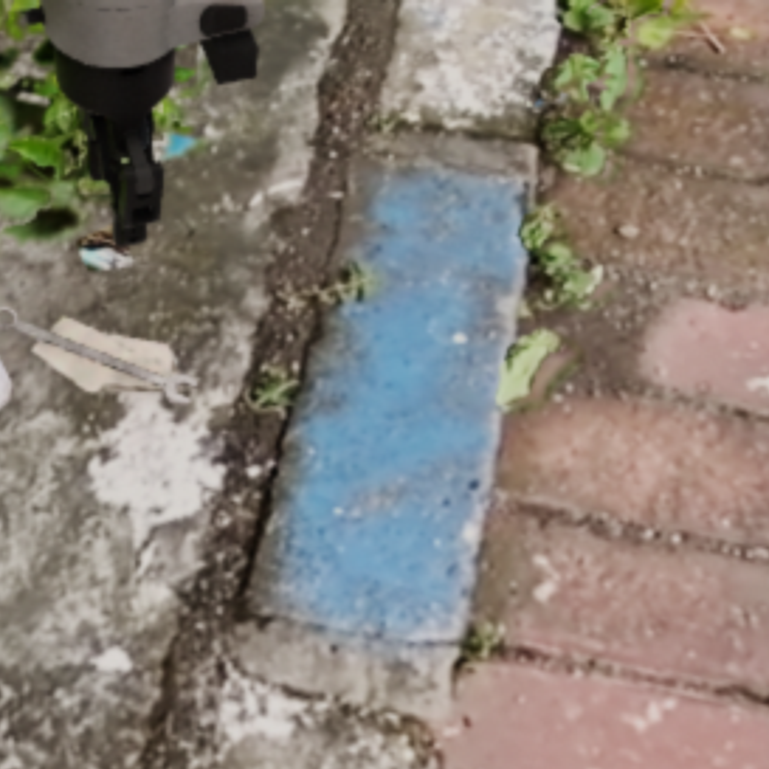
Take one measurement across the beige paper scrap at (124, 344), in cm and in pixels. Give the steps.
Physical span ≈ 8.7 cm
Opposite edges: (56, 319), (174, 364)
Span in pixels = √((174 - 56)² + (364 - 319)²) = 126 px
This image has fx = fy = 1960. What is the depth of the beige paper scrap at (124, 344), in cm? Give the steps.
Depth = focal length · physical span / span in pixels = 1960 · 8.7 / 126 = 135.3 cm
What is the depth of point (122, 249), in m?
1.370
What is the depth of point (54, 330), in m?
1.329
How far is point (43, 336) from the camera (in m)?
1.319
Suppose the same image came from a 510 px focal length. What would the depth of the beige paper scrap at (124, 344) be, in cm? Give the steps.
Depth = focal length · physical span / span in pixels = 510 · 8.7 / 126 = 35.2 cm
